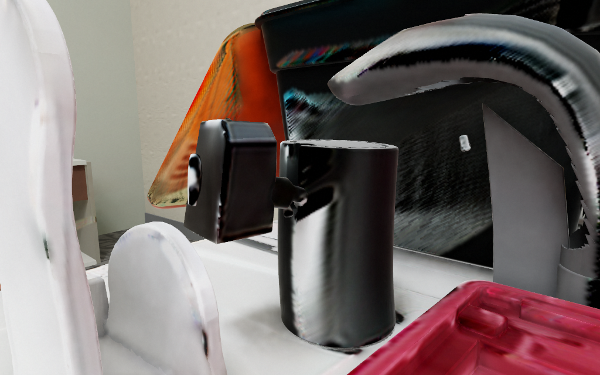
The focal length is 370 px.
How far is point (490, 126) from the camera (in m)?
0.153
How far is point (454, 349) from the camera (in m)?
0.103
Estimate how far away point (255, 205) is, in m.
0.109
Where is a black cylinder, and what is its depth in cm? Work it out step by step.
Pixel: (350, 223)
Edges: (183, 224), (393, 241)
Size in pixels = √((393 − 183)² + (241 − 224)²) = 211 px
Physical size ≈ 7.1 cm
Distance from the camera = focal length × physical size ÷ size in pixels = 370 × 7.1 ÷ 211 = 12.5 cm
